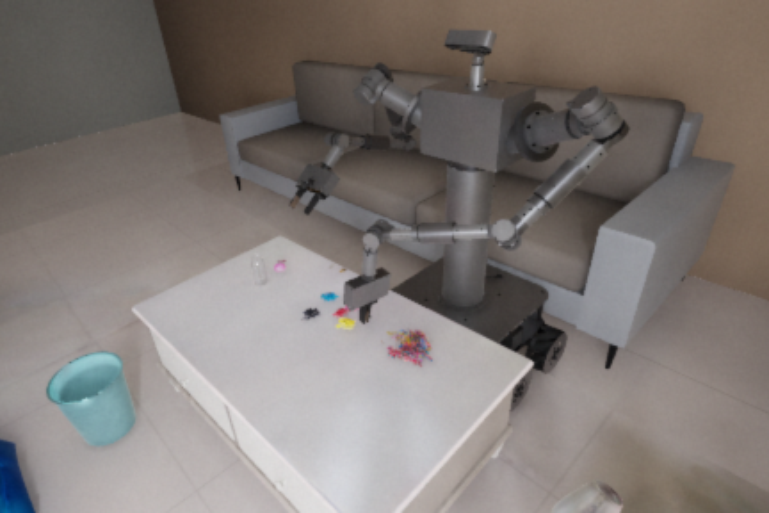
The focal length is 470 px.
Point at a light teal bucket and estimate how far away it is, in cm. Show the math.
Location: (100, 419)
Opposite edges: (69, 361), (129, 431)
Apparent size = sqrt((129 - 69)^2 + (431 - 361)^2) = 92 px
Real size ≈ 34.2 cm
Depth = focal length * real size / apparent size = 470 * 34.2 / 92 = 174.7 cm
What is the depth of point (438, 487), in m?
1.234
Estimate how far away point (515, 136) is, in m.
1.305
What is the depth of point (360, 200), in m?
2.568
